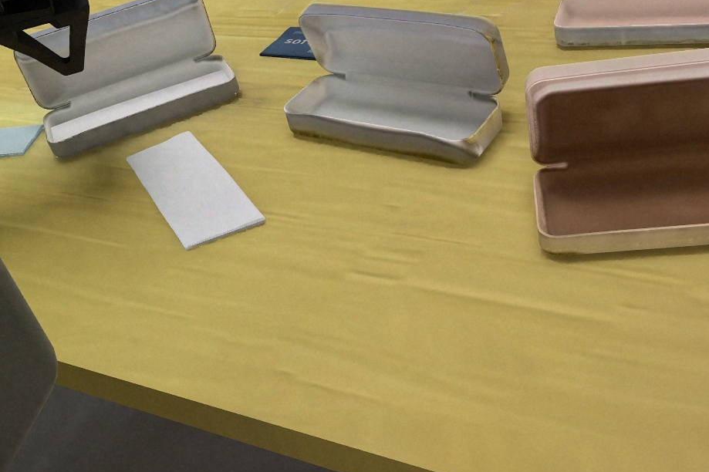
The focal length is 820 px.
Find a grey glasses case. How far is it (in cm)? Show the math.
Location: (423, 89)
Opposite edges: (387, 151), (410, 10)
Size in pixels = √((410 - 387)² + (151 - 10)²) = 143 px
Real size ≈ 9.9 cm
Depth = focal length × real size / size in pixels = 820 × 9.9 / 143 = 56.8 cm
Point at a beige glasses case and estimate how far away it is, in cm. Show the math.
Location: (642, 163)
Opposite edges: (656, 54), (670, 247)
Size in pixels = √((670 - 656)² + (247 - 54)²) = 194 px
Real size ≈ 10.6 cm
Depth = focal length × real size / size in pixels = 820 × 10.6 / 194 = 44.8 cm
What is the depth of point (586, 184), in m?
0.505
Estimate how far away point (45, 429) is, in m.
1.423
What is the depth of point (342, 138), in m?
0.591
